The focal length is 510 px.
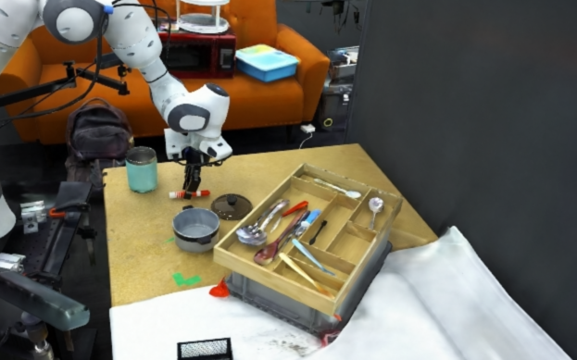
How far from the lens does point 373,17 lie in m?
1.772

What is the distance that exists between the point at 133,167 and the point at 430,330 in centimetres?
92.6

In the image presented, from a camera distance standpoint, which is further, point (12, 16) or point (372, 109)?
point (372, 109)

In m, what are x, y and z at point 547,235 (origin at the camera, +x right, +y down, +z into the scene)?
(0.575, 0.123, 1.144)

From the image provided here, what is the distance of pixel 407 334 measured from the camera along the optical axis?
110.8 centimetres

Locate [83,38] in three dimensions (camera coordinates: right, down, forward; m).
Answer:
(-0.409, -0.283, 1.026)

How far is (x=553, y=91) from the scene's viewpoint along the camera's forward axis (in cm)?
108.8

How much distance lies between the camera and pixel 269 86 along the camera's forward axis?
9.913ft

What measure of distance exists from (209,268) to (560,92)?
35.56 inches

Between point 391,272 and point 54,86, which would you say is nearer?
point 391,272

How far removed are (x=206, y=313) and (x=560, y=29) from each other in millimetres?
980

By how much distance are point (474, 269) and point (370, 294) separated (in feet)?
0.998

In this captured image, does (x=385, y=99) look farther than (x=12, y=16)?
Yes

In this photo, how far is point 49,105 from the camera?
2.621 metres

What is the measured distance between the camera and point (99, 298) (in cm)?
213.6

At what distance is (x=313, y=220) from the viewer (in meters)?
1.300

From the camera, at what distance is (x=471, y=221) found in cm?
139.0
